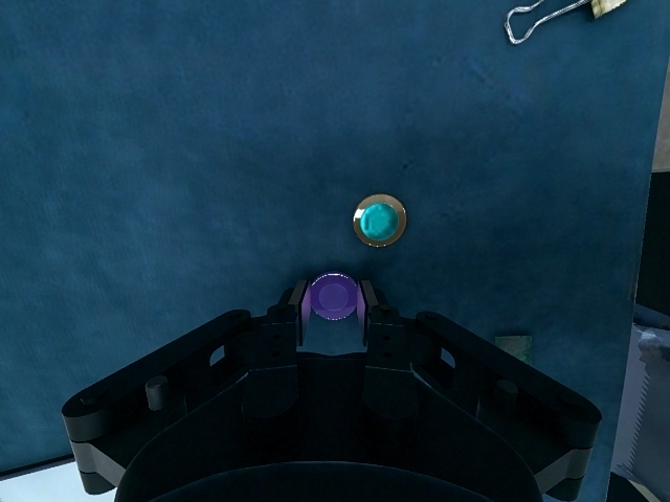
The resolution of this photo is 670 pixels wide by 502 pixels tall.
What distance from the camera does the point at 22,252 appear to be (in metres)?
0.158

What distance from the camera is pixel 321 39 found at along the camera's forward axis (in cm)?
13.1

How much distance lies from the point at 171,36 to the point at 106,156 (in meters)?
0.073

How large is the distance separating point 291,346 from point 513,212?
0.148 meters

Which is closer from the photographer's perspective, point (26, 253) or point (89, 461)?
point (89, 461)

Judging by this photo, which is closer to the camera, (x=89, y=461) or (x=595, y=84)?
(x=89, y=461)

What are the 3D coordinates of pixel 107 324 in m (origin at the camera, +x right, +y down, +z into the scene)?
(-0.150, 0.049, 0.170)

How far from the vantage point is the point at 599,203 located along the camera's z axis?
0.493 feet

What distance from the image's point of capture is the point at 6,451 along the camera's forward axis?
19.6 cm

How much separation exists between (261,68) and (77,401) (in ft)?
0.498

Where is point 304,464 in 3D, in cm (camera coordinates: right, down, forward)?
(-0.3, 2.2, 2.6)

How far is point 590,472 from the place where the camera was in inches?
7.83

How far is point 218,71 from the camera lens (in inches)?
5.30

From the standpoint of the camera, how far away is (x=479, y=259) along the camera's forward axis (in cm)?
15.9

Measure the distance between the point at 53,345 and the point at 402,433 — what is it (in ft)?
0.780

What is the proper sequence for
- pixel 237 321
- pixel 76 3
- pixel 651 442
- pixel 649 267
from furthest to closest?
pixel 651 442 → pixel 649 267 → pixel 76 3 → pixel 237 321

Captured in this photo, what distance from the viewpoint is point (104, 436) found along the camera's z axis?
0.063 m
